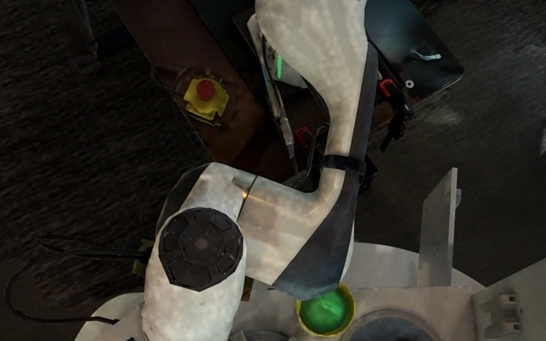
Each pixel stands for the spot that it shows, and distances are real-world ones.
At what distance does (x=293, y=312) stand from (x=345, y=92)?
40.3cm

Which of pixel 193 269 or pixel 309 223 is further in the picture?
pixel 309 223

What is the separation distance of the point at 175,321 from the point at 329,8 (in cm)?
31.7

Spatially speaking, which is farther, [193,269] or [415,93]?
[415,93]

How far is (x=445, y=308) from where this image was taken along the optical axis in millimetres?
901

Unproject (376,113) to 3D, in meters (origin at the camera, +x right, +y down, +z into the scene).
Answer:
(0.229, -0.125, 1.379)

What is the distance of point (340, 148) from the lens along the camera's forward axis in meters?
0.594

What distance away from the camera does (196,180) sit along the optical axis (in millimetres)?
588

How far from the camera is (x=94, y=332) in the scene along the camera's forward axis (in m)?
0.862

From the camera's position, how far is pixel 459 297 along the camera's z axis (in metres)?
0.909

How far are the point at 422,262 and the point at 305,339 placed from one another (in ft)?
1.276

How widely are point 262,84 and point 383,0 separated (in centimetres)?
37.1

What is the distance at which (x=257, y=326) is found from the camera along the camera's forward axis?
2.879ft

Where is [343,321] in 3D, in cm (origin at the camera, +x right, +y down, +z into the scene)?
(9.4, 20.1, 82.7)

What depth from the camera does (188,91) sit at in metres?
1.313

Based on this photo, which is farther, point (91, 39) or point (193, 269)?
point (91, 39)

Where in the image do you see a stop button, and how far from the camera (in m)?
(209, 94), 1.277 m

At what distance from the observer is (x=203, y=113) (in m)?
1.311
